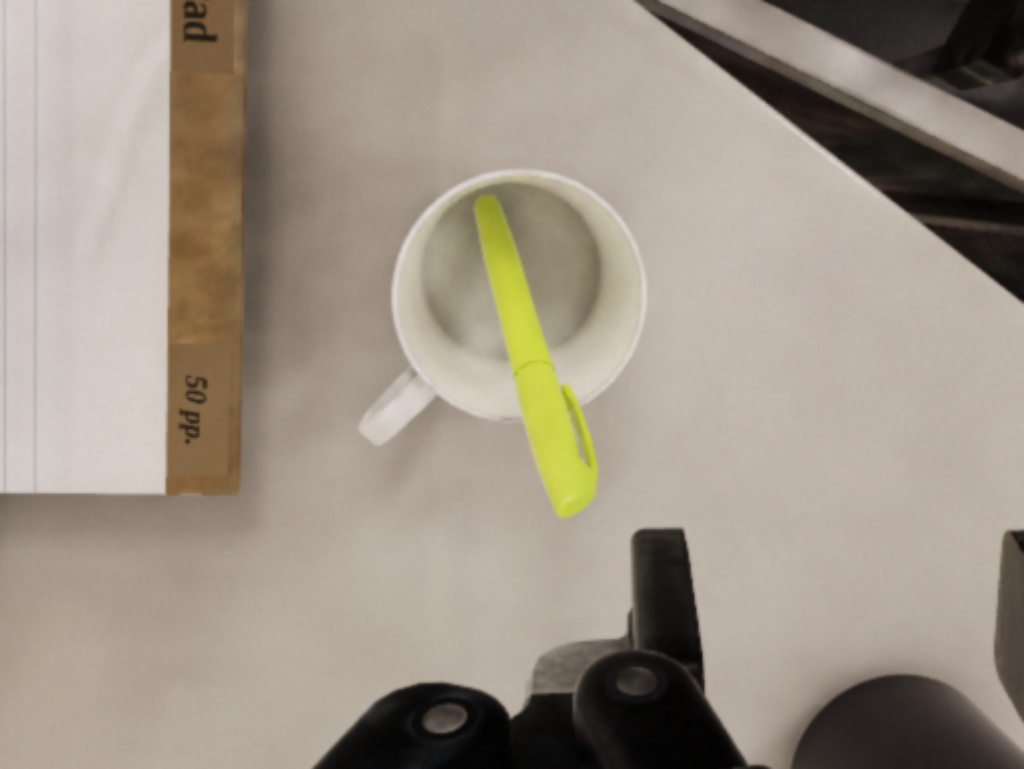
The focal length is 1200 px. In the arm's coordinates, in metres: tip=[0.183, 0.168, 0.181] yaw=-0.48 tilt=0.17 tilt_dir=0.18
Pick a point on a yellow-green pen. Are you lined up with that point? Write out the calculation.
Yellow-green pen: at (512, 308)
Going straight down, the gripper lands at: (611, 328)
Offset right in the image ≈ -0.037 m
Offset up in the image ≈ 0.015 m
Image right, in the arm's axes = (cos(yaw), sin(yaw)) = (cos(-0.48), sin(-0.48)) = (0.887, -0.462)
Image up, in the arm's axes = (-sin(yaw), cos(yaw)) = (0.462, 0.887)
Move = offset right * image right + offset up * image up = -0.037 * (0.887, -0.462) + 0.015 * (0.462, 0.887) = (-0.026, 0.030) m
New position = tip + move = (0.183, 0.168) + (-0.026, 0.030) = (0.157, 0.198) m
Distance to move = sqrt((-0.026)^2 + 0.030^2) = 0.040 m
Lined up (within 0.02 m)? 0.040 >= 0.02, so no
